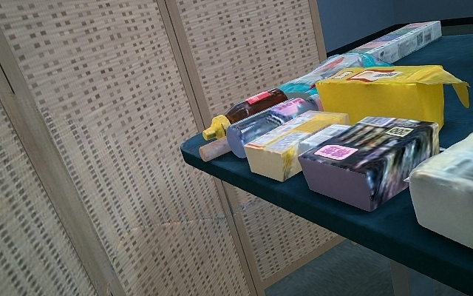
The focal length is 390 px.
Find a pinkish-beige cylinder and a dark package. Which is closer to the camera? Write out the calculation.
Pinkish-beige cylinder: at (204, 152), depth ≈ 59.6 cm
Dark package: at (365, 163), depth ≈ 37.3 cm
Comparison: 37.3 < 59.6
Answer: dark package
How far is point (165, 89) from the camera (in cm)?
101.5
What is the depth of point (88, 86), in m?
0.806
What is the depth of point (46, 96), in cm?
72.4
